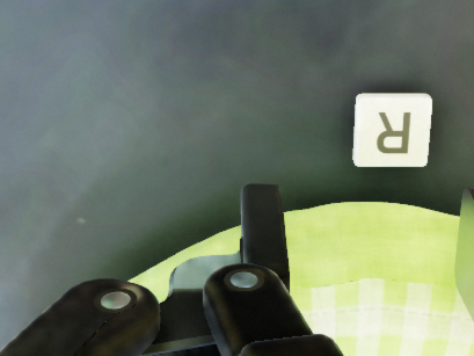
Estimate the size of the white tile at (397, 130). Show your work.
Real size ≈ 1.9 cm
Edges: (354, 130), (429, 130)
Size in the image = 429 − 354 = 75 px
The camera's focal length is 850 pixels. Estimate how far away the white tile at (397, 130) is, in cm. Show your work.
Depth = focal length × real size ÷ size in the image = 850 × 1.9 ÷ 75 = 21.5 cm
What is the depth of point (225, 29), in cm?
21.1
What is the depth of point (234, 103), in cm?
21.8
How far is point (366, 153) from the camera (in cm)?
21.7
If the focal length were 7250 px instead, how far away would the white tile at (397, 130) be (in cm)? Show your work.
Depth = focal length × real size ÷ size in the image = 7250 × 1.9 ÷ 75 = 183.7 cm
